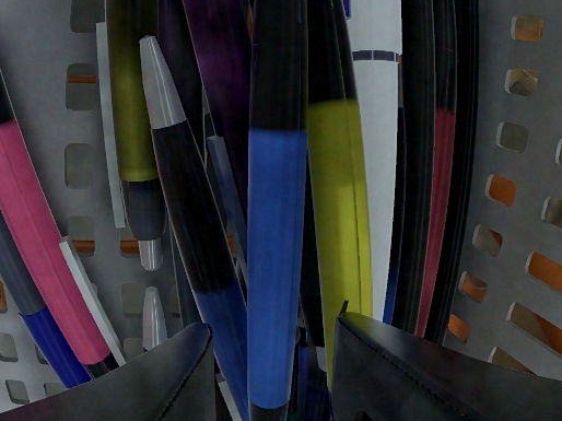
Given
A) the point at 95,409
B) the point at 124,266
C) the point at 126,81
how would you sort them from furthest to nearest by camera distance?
the point at 124,266 → the point at 126,81 → the point at 95,409

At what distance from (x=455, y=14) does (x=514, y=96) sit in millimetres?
27

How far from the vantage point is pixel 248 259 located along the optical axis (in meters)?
0.083

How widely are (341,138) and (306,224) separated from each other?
0.068 feet

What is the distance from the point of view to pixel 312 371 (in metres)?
0.116

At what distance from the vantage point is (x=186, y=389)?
0.125ft

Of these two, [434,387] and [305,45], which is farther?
[305,45]

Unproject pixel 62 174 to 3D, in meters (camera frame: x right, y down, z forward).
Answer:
(-0.052, -0.008, 0.089)

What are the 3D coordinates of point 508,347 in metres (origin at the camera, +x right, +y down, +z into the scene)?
(0.063, 0.037, 0.099)

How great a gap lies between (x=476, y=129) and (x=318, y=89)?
0.055 meters

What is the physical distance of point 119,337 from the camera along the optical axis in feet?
0.355

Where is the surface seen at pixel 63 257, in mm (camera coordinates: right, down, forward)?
(-51, 12, 89)

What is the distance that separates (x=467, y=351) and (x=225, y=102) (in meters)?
0.098

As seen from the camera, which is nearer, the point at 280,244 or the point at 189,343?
the point at 189,343

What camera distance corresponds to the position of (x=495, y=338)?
103 mm

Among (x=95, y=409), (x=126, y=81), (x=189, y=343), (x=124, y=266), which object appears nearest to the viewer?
(x=95, y=409)

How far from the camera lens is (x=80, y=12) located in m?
0.573

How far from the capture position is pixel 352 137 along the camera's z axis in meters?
0.077

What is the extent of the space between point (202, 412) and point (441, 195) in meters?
0.080

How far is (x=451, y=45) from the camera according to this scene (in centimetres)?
9.4

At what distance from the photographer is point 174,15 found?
0.076 m

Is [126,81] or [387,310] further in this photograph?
[387,310]

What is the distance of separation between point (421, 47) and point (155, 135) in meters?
0.063
